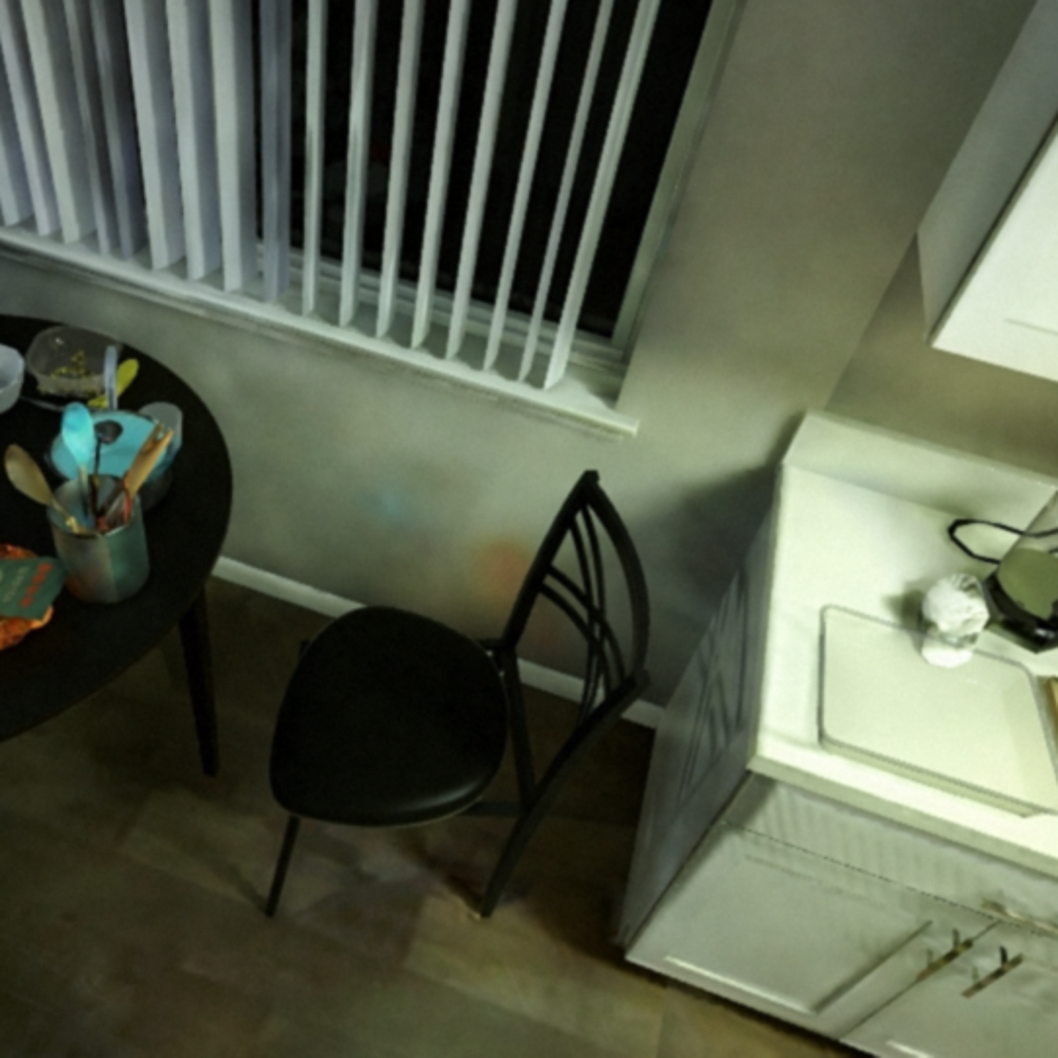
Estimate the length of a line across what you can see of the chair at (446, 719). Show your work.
Physical size ≈ 53.6 cm
Edges: (379, 605), (524, 850)
Apparent size = √((524 − 379)² + (850 − 605)²) = 285 px
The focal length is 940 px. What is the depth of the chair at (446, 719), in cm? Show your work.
Distance from the camera = focal length × physical size / apparent size = 940 × 53.6 / 285 = 176.8 cm
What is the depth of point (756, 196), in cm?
142.7
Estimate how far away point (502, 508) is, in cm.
201.8
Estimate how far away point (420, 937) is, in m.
1.895
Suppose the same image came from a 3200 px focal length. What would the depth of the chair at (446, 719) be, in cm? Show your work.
Distance from the camera = focal length × physical size / apparent size = 3200 × 53.6 / 285 = 601.8 cm
